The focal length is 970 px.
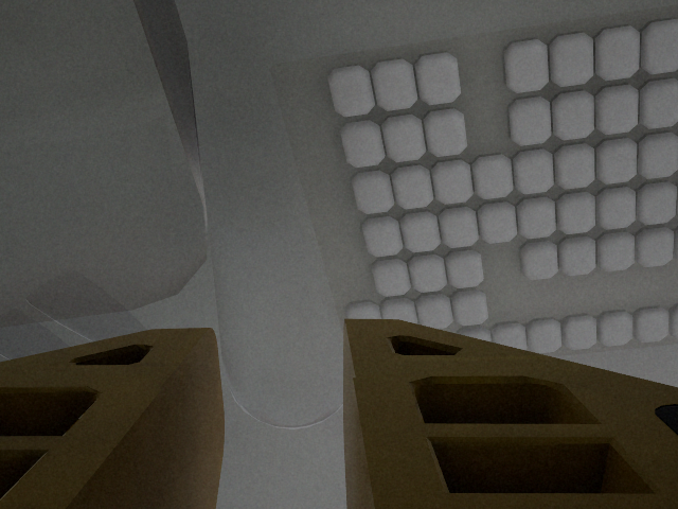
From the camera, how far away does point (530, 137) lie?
17.2 cm

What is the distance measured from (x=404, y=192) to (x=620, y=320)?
58mm

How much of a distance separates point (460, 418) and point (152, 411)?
0.02m

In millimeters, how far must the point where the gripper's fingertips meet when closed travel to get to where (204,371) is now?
11

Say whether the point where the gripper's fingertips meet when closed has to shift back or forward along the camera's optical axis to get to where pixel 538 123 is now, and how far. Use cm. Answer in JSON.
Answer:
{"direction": "forward", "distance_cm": 7.5}

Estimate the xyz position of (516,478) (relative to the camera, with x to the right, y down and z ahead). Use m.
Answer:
(0.011, 0.014, 0.060)

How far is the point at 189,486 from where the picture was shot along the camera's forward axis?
82 mm

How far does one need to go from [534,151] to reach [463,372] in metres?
0.11

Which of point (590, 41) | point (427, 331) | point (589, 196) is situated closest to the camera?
point (427, 331)

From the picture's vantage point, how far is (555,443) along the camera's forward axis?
0.06 meters

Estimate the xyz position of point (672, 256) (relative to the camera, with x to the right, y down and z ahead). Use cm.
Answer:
(6.6, 0.0, 19.2)

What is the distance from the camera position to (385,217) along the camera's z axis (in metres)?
0.19

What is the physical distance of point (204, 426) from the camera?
88 millimetres

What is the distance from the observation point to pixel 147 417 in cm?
6.7

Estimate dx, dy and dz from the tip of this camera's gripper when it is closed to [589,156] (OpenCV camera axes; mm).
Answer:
(51, -31, 79)

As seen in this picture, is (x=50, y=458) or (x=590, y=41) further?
(x=590, y=41)

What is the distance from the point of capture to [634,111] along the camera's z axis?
168 millimetres

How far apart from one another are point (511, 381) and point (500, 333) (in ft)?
0.46

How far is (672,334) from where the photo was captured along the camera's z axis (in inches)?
8.16

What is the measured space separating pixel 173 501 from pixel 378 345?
20 mm

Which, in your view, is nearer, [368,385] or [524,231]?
[368,385]

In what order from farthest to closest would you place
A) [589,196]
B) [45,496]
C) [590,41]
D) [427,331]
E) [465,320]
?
[465,320]
[589,196]
[590,41]
[427,331]
[45,496]

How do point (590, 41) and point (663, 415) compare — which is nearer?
point (663, 415)

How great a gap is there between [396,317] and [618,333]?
4.8 centimetres

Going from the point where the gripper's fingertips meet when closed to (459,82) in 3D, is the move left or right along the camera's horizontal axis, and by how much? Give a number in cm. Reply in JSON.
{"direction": "right", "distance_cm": 2.6}

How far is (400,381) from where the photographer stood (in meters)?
0.07

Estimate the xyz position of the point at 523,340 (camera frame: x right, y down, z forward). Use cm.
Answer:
(4.0, 1.9, 21.0)
